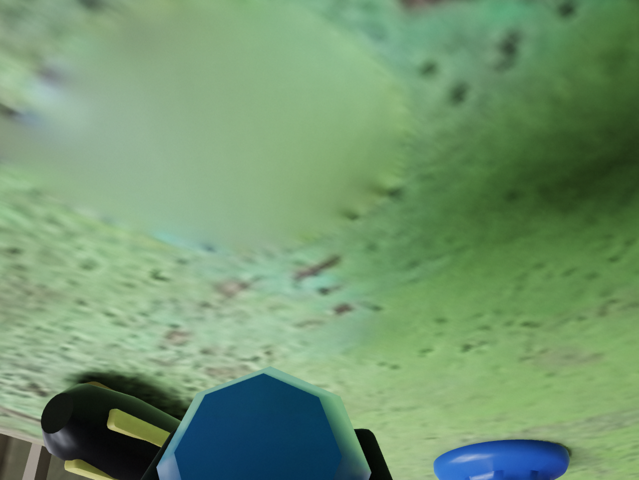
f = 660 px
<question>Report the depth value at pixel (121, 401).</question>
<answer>20.2cm</answer>
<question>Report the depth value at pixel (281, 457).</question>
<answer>8.4cm</answer>
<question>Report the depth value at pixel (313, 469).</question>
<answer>8.5cm</answer>
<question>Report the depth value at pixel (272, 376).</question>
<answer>9.2cm</answer>
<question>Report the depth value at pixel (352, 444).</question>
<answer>9.3cm</answer>
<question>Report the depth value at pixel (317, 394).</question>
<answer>9.2cm</answer>
